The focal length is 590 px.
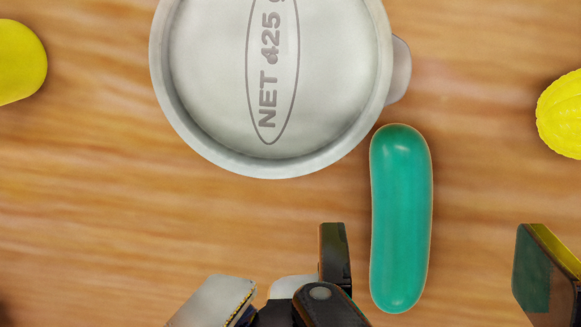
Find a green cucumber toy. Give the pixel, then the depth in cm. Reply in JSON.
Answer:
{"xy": [394, 259], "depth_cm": 20.9}

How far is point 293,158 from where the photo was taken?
0.562 feet

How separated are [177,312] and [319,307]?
0.028m

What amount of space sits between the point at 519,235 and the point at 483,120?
66 mm

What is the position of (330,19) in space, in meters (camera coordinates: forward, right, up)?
(0.160, 0.011, 0.039)

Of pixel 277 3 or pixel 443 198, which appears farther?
pixel 443 198

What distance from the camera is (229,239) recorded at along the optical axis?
0.234m

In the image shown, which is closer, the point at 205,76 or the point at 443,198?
the point at 205,76

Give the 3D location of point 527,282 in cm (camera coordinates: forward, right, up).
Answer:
(15.3, 6.2, -3.1)

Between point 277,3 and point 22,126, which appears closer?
point 277,3

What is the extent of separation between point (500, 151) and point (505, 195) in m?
0.018

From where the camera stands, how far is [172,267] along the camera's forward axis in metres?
0.239

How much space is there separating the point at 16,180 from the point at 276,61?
130mm

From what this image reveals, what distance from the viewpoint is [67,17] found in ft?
0.697

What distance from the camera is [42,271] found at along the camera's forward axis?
0.798 ft

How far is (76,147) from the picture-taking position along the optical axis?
227 mm

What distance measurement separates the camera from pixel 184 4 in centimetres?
16.1

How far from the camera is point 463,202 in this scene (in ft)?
0.734
